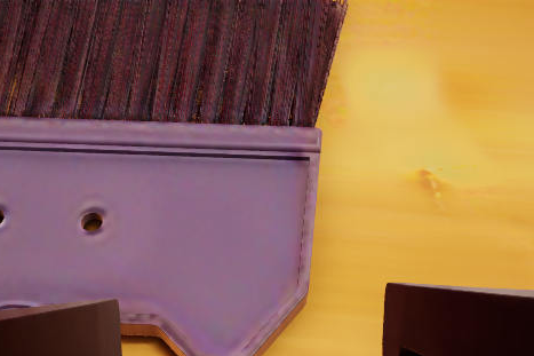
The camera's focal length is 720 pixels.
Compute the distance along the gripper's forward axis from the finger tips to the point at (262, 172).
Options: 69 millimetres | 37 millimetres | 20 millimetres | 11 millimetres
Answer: 69 millimetres
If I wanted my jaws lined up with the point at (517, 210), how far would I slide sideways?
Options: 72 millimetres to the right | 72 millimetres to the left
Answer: 72 millimetres to the right
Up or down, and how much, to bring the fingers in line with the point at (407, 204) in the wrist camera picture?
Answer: 2 millimetres up.
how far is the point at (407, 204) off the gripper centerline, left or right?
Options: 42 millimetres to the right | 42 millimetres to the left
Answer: 42 millimetres to the right
